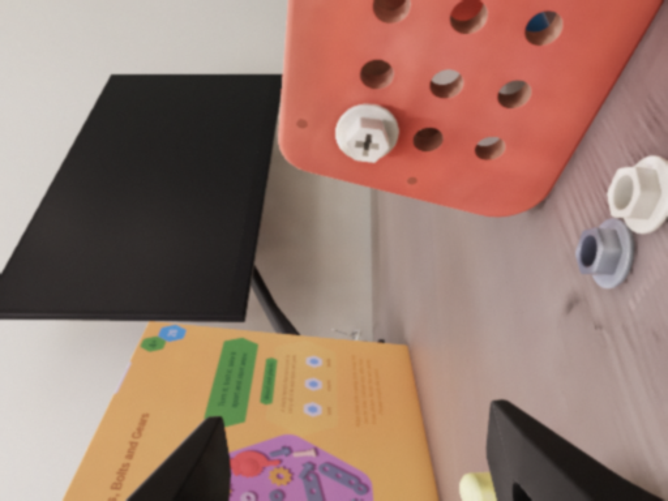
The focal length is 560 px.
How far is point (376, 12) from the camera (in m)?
0.252
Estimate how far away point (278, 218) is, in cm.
111.5
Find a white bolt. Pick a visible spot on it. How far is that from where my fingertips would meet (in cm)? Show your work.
Where the fingertips would meet: pixel (357, 433), depth ~ 10.9 cm
White bolt: pixel (358, 138), depth ~ 28.2 cm
Ahead = object depth - fingertip depth = 28.2 - 10.9 = 17.3 cm
Right of the fingertips ~ 0.8 cm
Down from the fingertips ~ -9.1 cm
Distance = sqrt(ahead**2 + right**2 + down**2) = sqrt(17.3**2 + 0.8**2 + (-9.1)**2) = 19.6 cm
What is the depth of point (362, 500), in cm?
47.1
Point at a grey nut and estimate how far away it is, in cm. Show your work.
Position in the image: (615, 247)
Opposite edges: (604, 220), (604, 288)
Size in the image = 288 - 220 = 68 px
Physical size ~ 3.2 cm
Depth = focal length * physical size / size in the image = 560 * 3.2 / 68 = 26.4 cm
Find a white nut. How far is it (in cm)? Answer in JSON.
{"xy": [638, 192], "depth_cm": 22.3}
